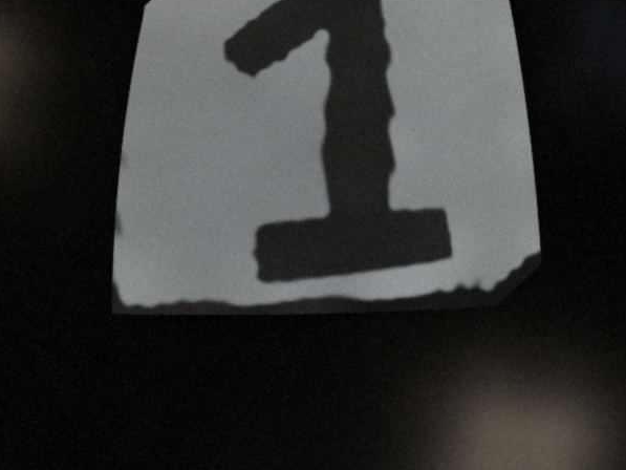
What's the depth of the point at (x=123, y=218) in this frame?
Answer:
7.1 cm
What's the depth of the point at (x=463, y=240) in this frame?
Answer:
7.4 cm
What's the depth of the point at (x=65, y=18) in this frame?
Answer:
8.3 cm
